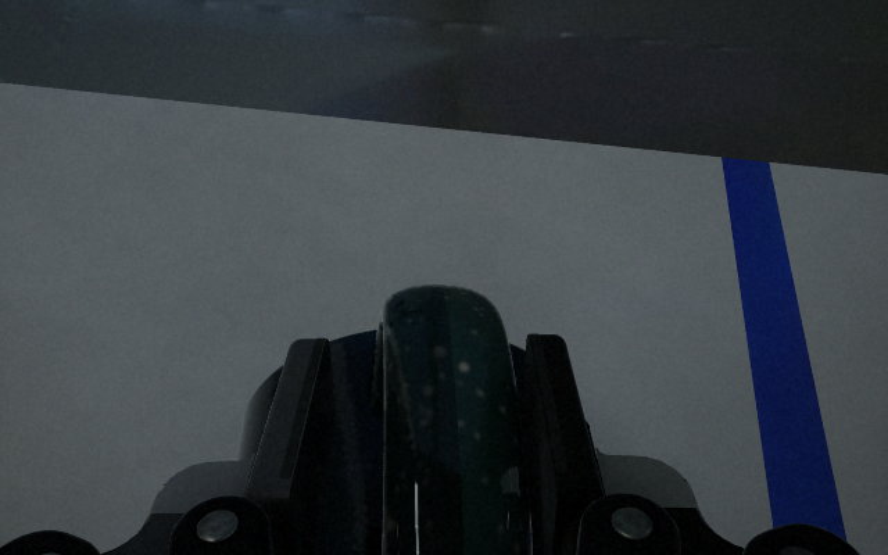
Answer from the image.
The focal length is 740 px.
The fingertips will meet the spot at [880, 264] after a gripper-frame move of 0.20 meters right, 0.08 meters down and 0.18 meters forward.
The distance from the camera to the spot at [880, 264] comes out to 0.33 meters.
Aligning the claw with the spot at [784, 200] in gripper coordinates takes 0.17 meters right and 0.07 meters down.
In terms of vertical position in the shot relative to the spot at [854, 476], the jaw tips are further up.
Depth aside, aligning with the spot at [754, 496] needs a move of 0.11 meters right and 0.11 meters down.
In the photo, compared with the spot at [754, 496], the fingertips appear higher.
